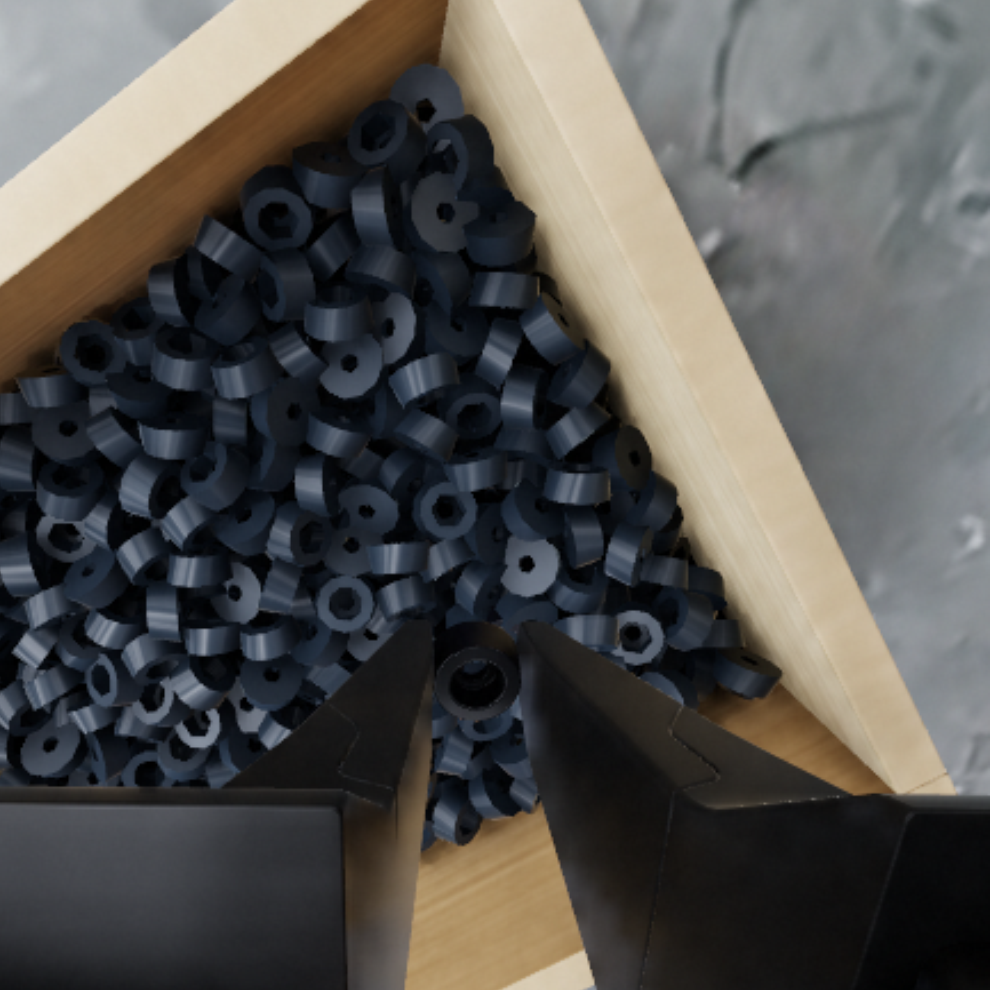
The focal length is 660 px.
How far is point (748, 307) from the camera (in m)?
0.189
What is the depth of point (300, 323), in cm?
14.9
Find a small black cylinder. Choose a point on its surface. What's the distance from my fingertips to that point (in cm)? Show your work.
Where the fingertips would meet: pixel (464, 651), depth ≈ 11.0 cm
Small black cylinder: pixel (499, 655), depth ≈ 10.3 cm
Ahead = object depth − fingertip depth = 10.3 − 11.0 = -0.7 cm
Right of the fingertips ≈ 0.5 cm
Down from the fingertips ≈ -0.1 cm
Distance = √(ahead² + right² + down²) = √((-0.7)² + 0.5² + (-0.1)²) = 0.9 cm
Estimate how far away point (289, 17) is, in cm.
9.4
